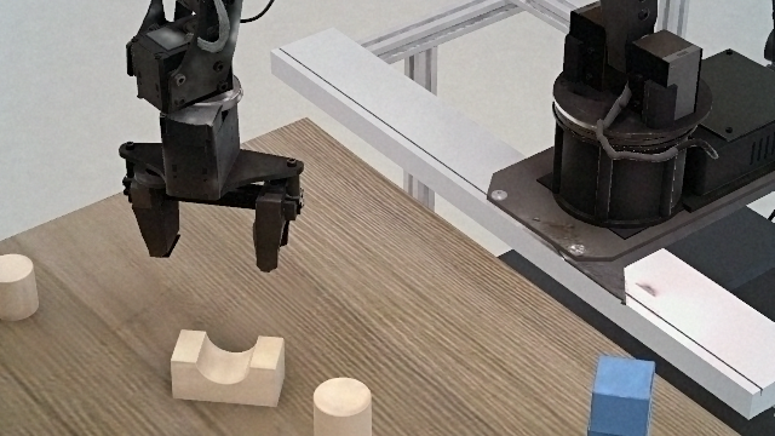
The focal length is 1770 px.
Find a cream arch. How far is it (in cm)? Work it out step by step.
Pixel: (219, 377)
Opposite edges: (170, 363), (284, 372)
Size in the image = sqrt((284 - 170)^2 + (372 - 363)^2) = 114 px
True size ≈ 6.7 cm
Distance = focal length * true size / size in the image = 1770 * 6.7 / 114 = 104.0 cm
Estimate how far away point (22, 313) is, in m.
1.089
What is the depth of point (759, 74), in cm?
124.5
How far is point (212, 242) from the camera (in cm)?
115.6
